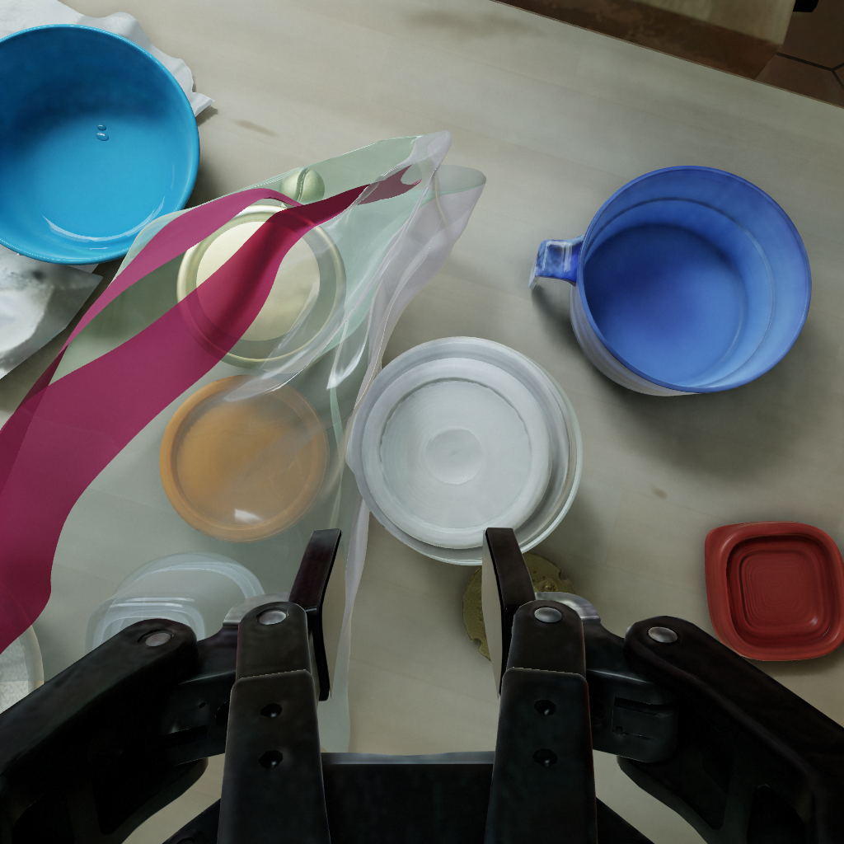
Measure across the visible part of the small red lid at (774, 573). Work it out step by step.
True size ≈ 6.8 cm
Opposite edges: (774, 521), (774, 661)
Size in pixels = 661 - 521 = 140 px
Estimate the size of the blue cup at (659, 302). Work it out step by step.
True size ≈ 11.3 cm
Opposite edges: (585, 354), (787, 215)
Size in pixels = sqrt((787 - 585)^2 + (354 - 215)^2) = 245 px
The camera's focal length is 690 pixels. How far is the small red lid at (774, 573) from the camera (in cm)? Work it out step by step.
Depth = focal length * true size / size in pixels = 690 * 6.8 / 140 = 33.5 cm
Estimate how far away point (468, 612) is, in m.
0.345
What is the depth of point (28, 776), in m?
0.089
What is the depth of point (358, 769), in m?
0.090
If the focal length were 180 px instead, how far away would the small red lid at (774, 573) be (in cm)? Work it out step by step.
Depth = focal length * true size / size in pixels = 180 * 6.8 / 140 = 8.7 cm
